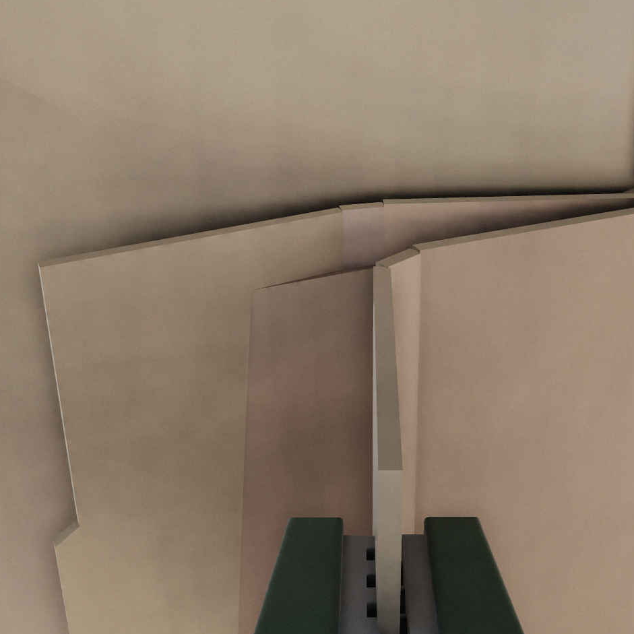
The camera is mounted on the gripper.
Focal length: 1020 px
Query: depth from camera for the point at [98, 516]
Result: 11.4 centimetres
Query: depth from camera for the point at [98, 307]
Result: 10.4 centimetres
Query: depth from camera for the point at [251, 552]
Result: 12.4 centimetres
